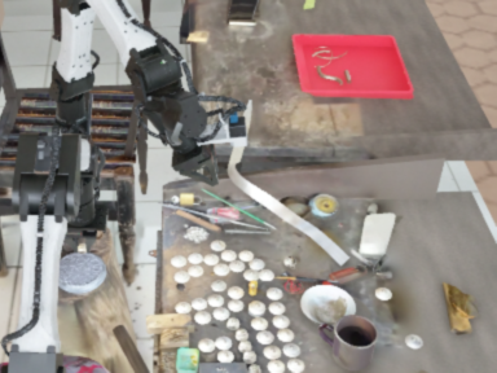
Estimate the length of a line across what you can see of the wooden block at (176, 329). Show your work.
Real size ~ 7.9 cm
Edge pixels: (147, 331), (194, 329)
Size in pixels = sqrt((194 - 147)**2 + (331 - 329)**2) = 47 px
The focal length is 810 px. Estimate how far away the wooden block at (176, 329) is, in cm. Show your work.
Depth = focal length * real size / size in pixels = 810 * 7.9 / 47 = 136.1 cm
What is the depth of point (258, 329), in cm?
138.0
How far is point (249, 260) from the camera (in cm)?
150.4
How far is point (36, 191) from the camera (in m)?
1.18
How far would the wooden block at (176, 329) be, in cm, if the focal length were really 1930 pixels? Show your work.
Depth = focal length * real size / size in pixels = 1930 * 7.9 / 47 = 324.4 cm
